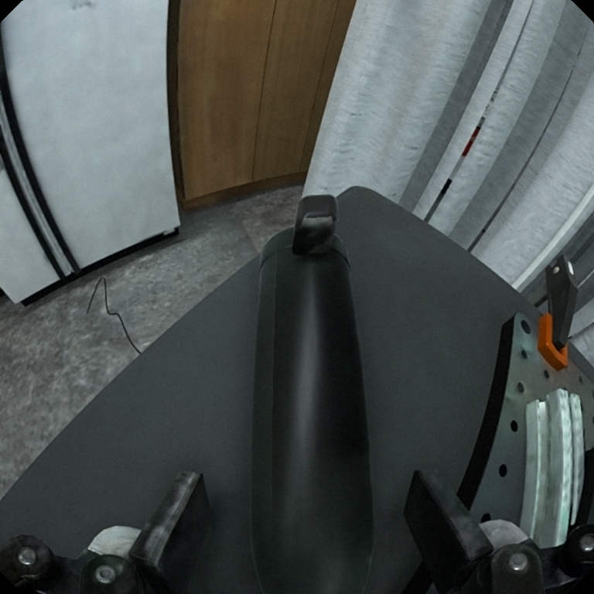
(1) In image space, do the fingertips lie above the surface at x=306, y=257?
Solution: No
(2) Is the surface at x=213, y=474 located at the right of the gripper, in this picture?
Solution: No
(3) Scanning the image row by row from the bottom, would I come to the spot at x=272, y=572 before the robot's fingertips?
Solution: Yes
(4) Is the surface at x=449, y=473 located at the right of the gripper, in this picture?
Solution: Yes
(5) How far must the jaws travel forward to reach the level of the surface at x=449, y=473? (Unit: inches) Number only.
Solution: 1
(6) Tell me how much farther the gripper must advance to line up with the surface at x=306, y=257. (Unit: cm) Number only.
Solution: 3
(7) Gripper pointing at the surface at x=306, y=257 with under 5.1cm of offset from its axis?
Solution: No
